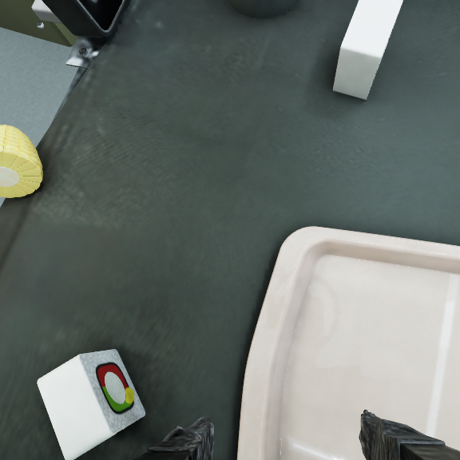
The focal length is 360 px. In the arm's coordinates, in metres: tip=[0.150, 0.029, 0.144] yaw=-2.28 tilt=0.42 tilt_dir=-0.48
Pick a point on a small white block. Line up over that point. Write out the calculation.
Small white block: at (362, 56)
Going straight down, the gripper lands at: (286, 390)
Offset right in the picture: about 0.043 m
Offset up in the picture: about 0.163 m
Picture right, in the arm's axes = (cos(yaw), sin(yaw)) = (cos(-2.28), sin(-2.28)) = (-0.651, -0.759)
Picture up, in the arm's axes = (-sin(yaw), cos(yaw)) = (0.759, -0.651)
Move = offset right * picture right + offset up * picture up = 0.043 * (-0.651, -0.759) + 0.163 * (0.759, -0.651) = (0.096, -0.139) m
Target = tip + move = (0.150, 0.029) + (0.096, -0.139) = (0.246, -0.110) m
Distance to move = sqrt(0.096^2 + (-0.139)^2) = 0.169 m
Already lined up (within 0.02 m)? 0.169 >= 0.02, so no
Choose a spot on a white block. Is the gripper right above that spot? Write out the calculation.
White block: at (87, 396)
Going straight down, the gripper lands at: (286, 390)
Offset right in the picture: about -0.084 m
Offset up in the picture: about 0.002 m
Picture right, in the arm's axes = (cos(yaw), sin(yaw)) = (cos(-2.28), sin(-2.28)) = (-0.651, -0.759)
Picture up, in the arm's axes = (-sin(yaw), cos(yaw)) = (0.759, -0.651)
Move = offset right * picture right + offset up * picture up = -0.084 * (-0.651, -0.759) + 0.002 * (0.759, -0.651) = (0.056, 0.062) m
Target = tip + move = (0.150, 0.029) + (0.056, 0.062) = (0.206, 0.091) m
Distance to move = sqrt(0.056^2 + 0.062^2) = 0.084 m
Lined up (within 0.02 m)? 0.084 >= 0.02, so no
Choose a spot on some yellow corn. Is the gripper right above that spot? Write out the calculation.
Yellow corn: at (19, 163)
Going straight down, the gripper lands at: (286, 390)
Offset right in the picture: about -0.144 m
Offset up in the picture: about 0.117 m
Picture right, in the arm's axes = (cos(yaw), sin(yaw)) = (cos(-2.28), sin(-2.28)) = (-0.651, -0.759)
Picture up, in the arm's axes = (-sin(yaw), cos(yaw)) = (0.759, -0.651)
Move = offset right * picture right + offset up * picture up = -0.144 * (-0.651, -0.759) + 0.117 * (0.759, -0.651) = (0.183, 0.033) m
Target = tip + move = (0.150, 0.029) + (0.183, 0.033) = (0.333, 0.062) m
Distance to move = sqrt(0.183^2 + 0.033^2) = 0.186 m
Lined up (within 0.02 m)? 0.186 >= 0.02, so no
